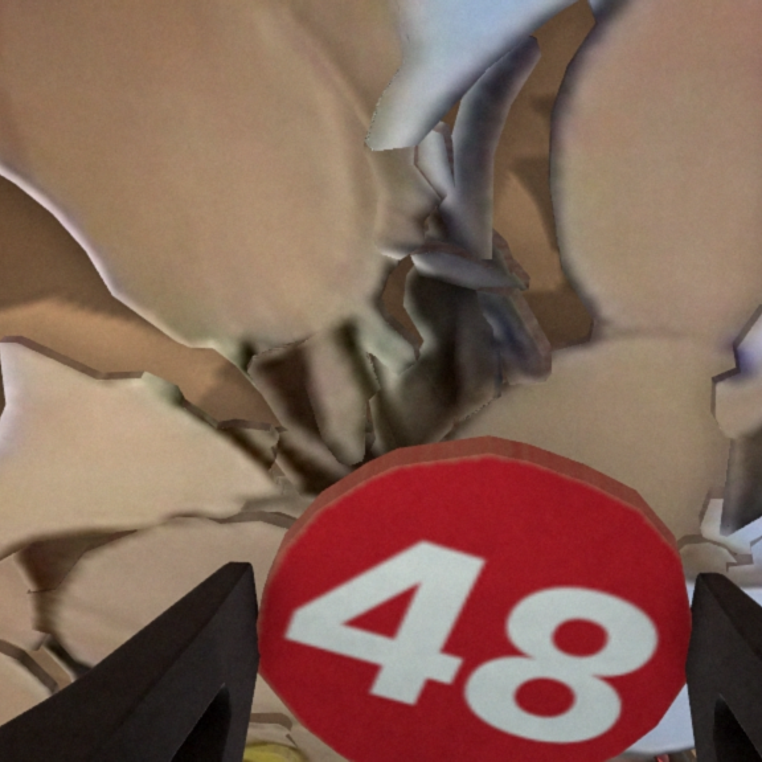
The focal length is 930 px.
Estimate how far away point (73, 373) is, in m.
0.140
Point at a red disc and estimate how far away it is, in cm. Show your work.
Position in the image: (577, 654)
Edge pixels: (262, 598), (688, 598)
Apparent size = 688 - 262 = 426 px
Actual size ≈ 5.2 cm
Depth = focal length × actual size / apparent size = 930 × 5.2 / 426 = 11.4 cm
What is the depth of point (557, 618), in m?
0.114
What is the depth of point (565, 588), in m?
0.112
